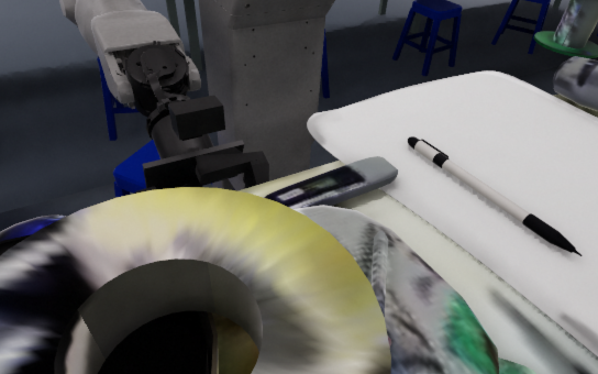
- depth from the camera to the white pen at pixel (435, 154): 13.7 inches.
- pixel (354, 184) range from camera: 12.3 inches.
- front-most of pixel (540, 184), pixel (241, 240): Pixel (241, 240).
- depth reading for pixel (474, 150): 14.7 inches.
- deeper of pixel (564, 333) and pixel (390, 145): Pixel (390, 145).
